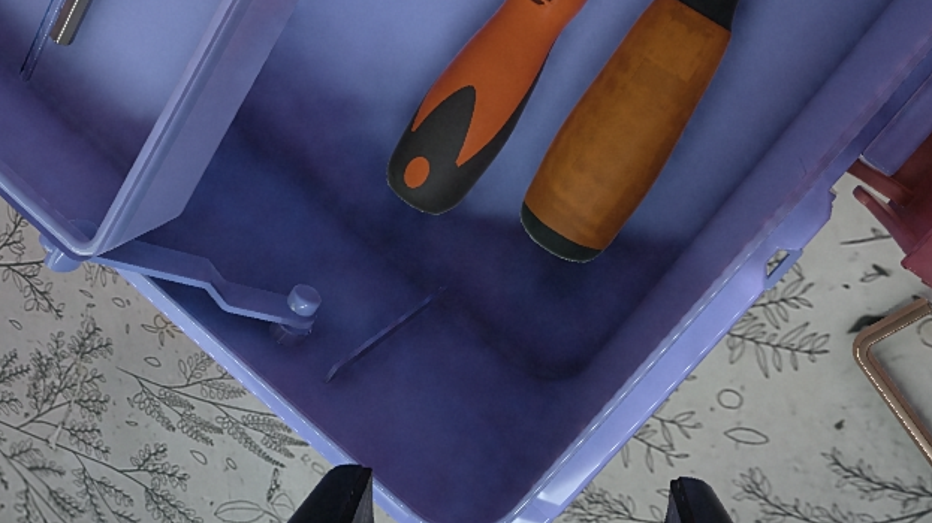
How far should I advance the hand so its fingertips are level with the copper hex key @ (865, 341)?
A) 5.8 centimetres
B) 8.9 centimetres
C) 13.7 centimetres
B

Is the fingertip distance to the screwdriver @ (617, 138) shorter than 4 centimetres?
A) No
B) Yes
A

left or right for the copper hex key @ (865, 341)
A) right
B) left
A

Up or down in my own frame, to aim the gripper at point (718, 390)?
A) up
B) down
B

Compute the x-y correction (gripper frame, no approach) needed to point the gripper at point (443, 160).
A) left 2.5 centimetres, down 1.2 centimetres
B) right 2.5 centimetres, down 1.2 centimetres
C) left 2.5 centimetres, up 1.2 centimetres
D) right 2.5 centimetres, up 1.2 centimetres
A

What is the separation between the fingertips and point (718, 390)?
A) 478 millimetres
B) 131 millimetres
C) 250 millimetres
B

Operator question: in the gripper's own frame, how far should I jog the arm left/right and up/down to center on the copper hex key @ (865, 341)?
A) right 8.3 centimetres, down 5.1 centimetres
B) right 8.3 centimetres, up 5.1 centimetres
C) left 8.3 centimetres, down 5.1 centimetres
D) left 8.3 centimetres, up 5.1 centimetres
A

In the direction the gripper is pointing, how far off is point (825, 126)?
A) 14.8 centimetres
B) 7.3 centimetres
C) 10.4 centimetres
B

